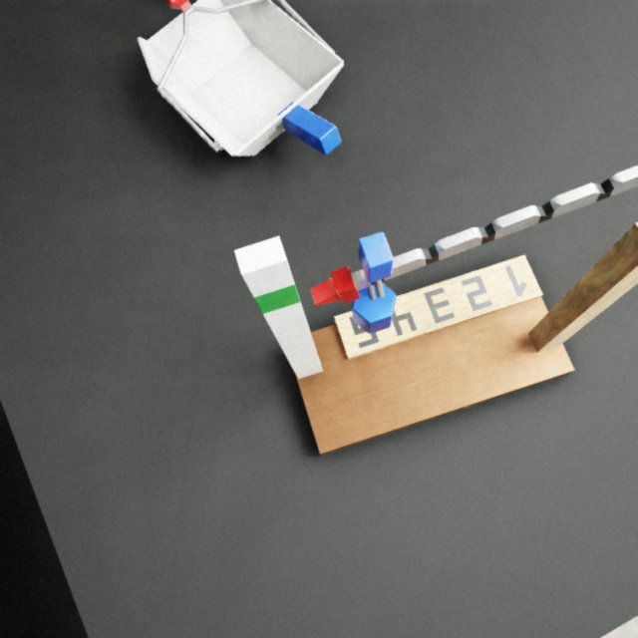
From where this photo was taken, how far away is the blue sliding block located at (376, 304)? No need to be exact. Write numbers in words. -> thirty-one centimetres
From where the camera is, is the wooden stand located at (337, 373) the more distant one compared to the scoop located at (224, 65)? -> no
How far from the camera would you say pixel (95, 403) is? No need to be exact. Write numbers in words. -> forty-two centimetres
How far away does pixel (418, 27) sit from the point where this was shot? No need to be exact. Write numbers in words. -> forty-nine centimetres
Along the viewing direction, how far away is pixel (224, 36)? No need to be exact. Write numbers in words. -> forty-eight centimetres
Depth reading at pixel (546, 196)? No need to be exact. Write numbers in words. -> forty-four centimetres
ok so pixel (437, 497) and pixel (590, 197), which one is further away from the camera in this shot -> pixel (437, 497)
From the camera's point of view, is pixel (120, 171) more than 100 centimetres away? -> no
